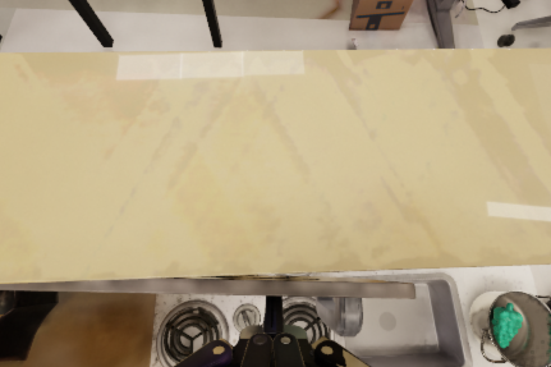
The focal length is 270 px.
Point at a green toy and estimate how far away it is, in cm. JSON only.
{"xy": [510, 320], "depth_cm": 50.6}
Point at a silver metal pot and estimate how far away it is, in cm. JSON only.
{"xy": [545, 343], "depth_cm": 49.4}
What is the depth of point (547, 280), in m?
1.113
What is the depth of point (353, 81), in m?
0.189
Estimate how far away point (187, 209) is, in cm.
16.0
